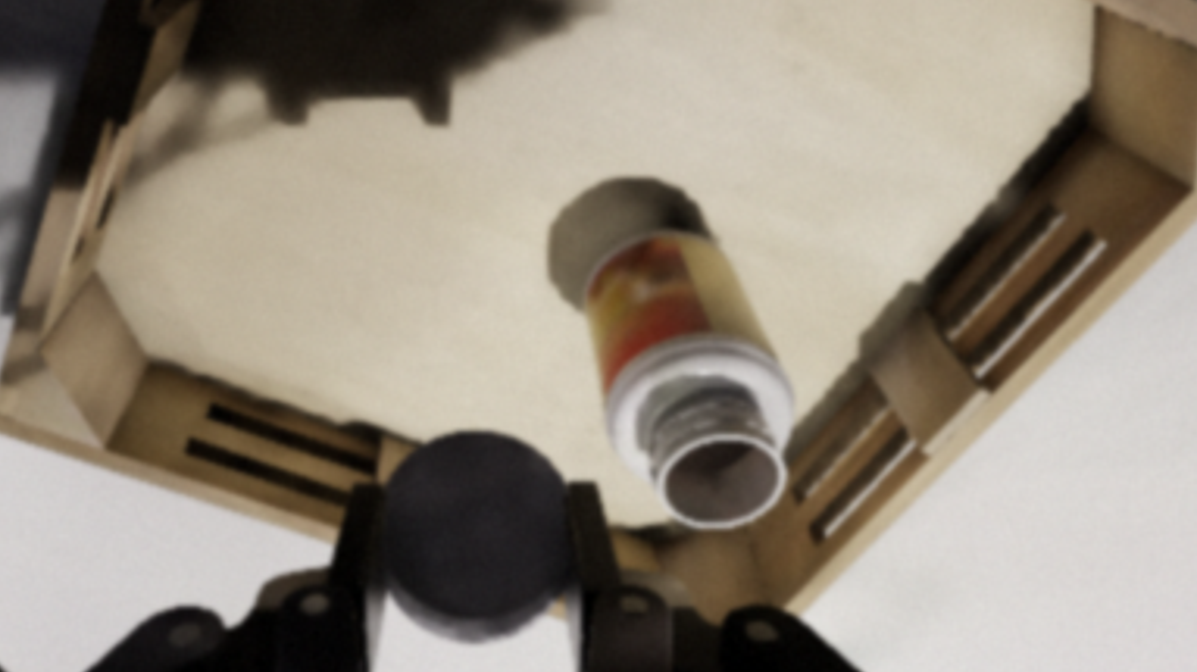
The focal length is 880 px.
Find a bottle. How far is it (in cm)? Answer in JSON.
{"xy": [676, 436], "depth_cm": 23.6}
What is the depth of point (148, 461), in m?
0.298
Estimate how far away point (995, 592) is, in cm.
40.5
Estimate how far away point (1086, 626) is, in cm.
41.6
